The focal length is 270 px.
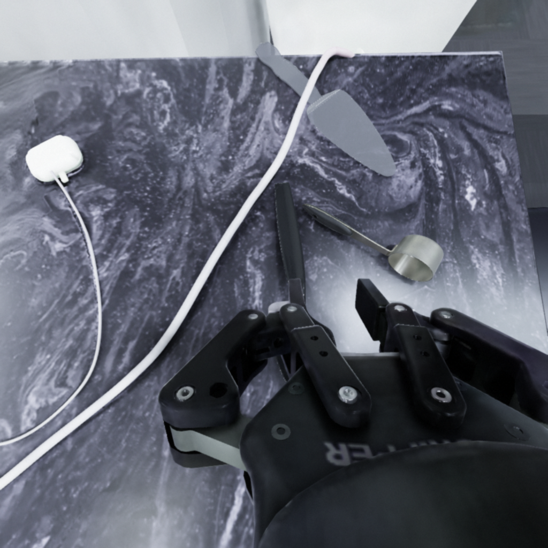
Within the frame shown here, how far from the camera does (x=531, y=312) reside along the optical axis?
25.8cm

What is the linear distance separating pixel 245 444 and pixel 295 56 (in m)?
0.421

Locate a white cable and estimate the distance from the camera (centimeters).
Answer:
(7,478), 24.1 centimeters

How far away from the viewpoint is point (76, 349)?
27.2cm

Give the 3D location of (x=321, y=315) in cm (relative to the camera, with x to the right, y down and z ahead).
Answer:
(4.8, 4.2, 26.7)

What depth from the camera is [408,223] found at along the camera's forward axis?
283 millimetres

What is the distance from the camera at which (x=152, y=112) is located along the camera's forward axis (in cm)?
33.1

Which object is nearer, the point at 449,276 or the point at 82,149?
the point at 449,276

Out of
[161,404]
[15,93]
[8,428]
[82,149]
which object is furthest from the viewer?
[15,93]

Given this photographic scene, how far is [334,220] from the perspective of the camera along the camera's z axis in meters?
0.267

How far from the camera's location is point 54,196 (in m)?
0.312

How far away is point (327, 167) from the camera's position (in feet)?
0.992

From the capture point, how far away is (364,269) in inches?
10.82

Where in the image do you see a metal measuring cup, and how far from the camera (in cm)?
(426,257), 23.2 cm

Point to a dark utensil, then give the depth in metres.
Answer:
[289,253], 0.264 metres

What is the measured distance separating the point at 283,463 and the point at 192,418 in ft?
0.096

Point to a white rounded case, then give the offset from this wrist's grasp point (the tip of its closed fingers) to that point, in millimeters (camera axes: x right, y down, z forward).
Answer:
[53, 154], offset (-283, -146, 126)

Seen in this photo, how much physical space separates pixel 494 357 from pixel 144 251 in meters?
0.301

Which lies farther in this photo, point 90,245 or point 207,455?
point 90,245

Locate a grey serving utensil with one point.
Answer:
(354, 126)

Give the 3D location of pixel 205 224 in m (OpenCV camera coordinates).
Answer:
(-0.076, -0.055, 0.295)

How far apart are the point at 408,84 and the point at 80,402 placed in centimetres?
50.4
